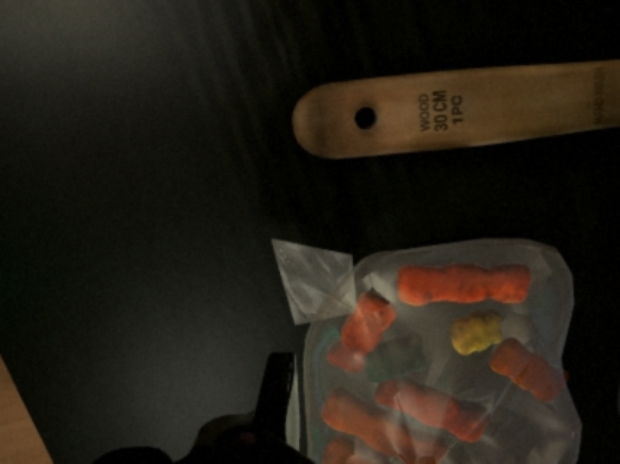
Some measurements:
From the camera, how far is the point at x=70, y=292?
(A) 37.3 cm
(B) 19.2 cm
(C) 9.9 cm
(B) 19.2 cm
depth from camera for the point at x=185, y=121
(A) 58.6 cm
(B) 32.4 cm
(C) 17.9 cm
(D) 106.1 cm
(C) 17.9 cm
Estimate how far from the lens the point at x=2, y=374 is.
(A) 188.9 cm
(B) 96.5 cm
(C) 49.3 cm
(B) 96.5 cm
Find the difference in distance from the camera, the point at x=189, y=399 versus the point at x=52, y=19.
2.6 cm
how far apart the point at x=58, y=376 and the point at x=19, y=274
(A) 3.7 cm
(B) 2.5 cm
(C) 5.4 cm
(A) 3.7 cm
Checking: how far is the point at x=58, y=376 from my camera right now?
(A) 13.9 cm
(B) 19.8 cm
(B) 19.8 cm
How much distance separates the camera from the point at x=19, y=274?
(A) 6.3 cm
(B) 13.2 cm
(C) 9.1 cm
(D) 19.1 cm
(D) 19.1 cm
